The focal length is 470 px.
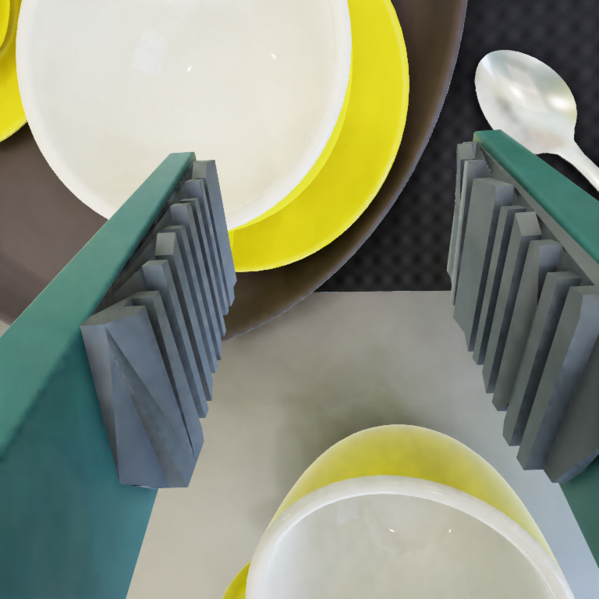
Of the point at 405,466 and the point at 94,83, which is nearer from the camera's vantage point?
the point at 405,466

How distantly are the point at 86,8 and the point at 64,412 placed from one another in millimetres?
154

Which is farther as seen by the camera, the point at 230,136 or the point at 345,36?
the point at 230,136

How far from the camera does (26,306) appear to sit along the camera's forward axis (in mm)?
219

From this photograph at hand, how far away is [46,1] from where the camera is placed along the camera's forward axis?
0.132 metres

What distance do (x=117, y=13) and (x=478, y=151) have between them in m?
0.141

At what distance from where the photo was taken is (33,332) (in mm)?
38

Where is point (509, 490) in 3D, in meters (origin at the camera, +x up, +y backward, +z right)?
(-0.057, -0.140, 0.063)

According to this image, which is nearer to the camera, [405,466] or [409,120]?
[405,466]

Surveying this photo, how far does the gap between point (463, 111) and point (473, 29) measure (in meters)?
0.029

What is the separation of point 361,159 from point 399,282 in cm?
5.2

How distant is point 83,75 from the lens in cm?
15.2

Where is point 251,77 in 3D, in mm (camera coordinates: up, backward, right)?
(82, -172, -18)

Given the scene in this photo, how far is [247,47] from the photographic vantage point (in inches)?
6.67

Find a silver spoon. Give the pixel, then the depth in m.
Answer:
[514, 101], 0.170 m

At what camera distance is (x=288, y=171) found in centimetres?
12.2

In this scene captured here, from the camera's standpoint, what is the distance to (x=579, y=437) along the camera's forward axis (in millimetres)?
42

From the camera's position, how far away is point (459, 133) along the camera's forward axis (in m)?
0.177
